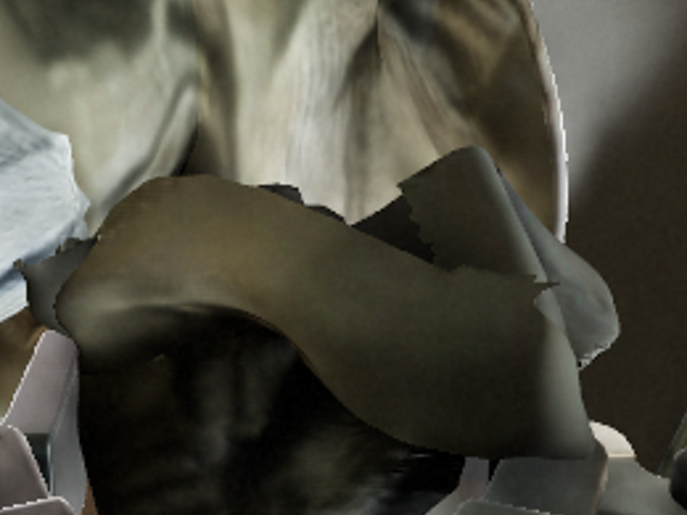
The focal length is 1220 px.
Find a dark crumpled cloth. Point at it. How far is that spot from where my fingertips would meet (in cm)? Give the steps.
Where the fingertips would meet: pixel (278, 376), depth ~ 19.7 cm
Dark crumpled cloth: pixel (447, 326), depth ~ 13.3 cm
Ahead = object depth - fingertip depth = 13.3 - 19.7 = -6.4 cm
Right of the fingertips ~ 1.9 cm
Down from the fingertips ~ -1.4 cm
Distance = sqrt(ahead**2 + right**2 + down**2) = sqrt((-6.4)**2 + 1.9**2 + (-1.4)**2) = 6.8 cm
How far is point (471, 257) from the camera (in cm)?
15.3
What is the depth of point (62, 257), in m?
0.159
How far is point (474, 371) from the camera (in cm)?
13.0
